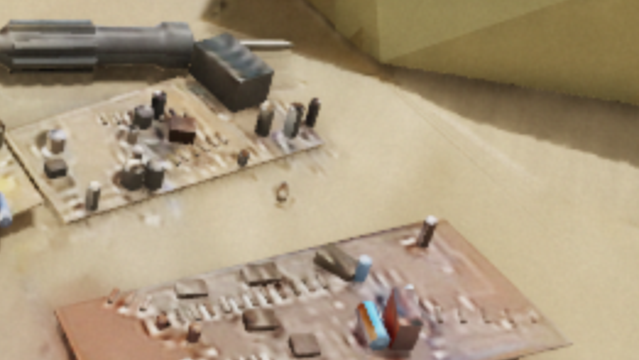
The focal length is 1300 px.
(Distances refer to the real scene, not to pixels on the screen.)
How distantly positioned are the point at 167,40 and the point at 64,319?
0.521 ft

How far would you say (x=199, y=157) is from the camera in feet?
1.68

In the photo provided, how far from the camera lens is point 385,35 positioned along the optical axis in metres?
0.59

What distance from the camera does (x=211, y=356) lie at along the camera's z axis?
0.42 metres

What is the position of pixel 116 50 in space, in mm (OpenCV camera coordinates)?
(-84, -54, 537)

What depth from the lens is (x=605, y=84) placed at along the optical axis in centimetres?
61.2

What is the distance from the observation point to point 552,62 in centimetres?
60.2

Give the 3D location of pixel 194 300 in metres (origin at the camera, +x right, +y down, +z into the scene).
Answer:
(-0.042, 0.041, 0.441)

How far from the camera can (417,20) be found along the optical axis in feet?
1.93

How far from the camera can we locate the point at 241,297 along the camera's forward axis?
1.460ft

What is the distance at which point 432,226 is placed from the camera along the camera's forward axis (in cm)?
47.0
